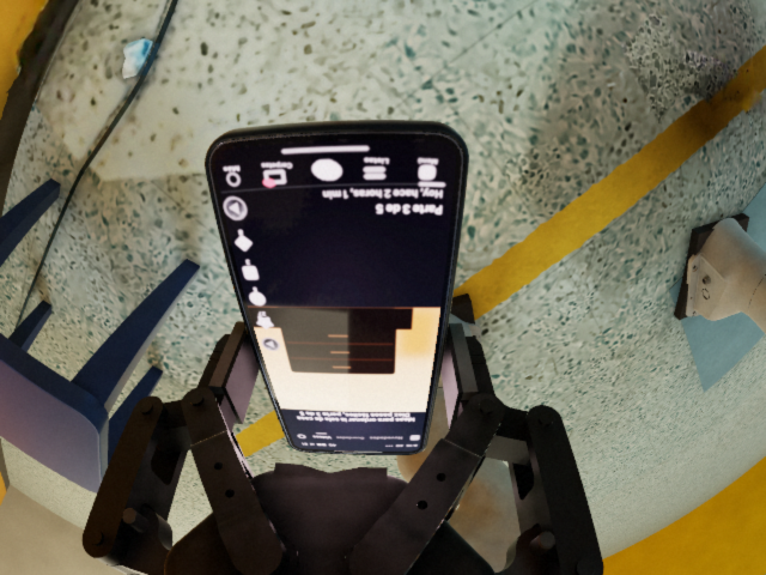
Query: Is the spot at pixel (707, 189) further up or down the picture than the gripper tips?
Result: up
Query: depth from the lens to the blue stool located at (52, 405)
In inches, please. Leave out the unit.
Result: 9.4
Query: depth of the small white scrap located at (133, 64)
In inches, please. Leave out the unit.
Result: 12.0
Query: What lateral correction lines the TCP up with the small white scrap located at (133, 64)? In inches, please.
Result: left: 11.2
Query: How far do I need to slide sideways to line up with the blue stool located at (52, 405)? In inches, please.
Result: left: 12.3
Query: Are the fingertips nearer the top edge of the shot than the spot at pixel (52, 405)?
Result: yes
